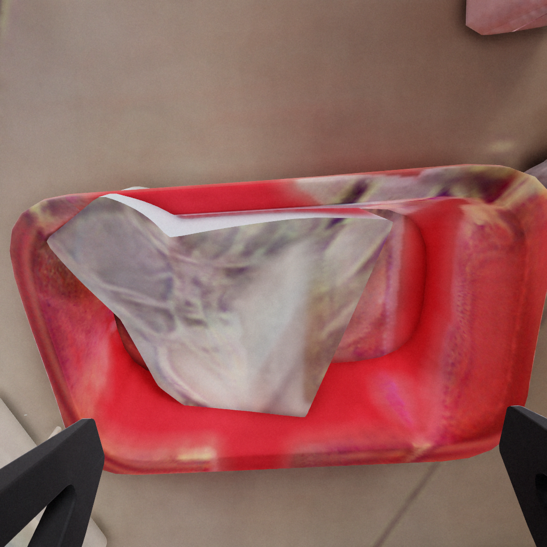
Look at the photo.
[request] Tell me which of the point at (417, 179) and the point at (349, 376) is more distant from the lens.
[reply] The point at (349, 376)
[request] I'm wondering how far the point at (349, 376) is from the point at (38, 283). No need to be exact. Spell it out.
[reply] Sixteen centimetres
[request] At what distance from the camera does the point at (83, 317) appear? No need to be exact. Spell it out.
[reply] Twenty-two centimetres
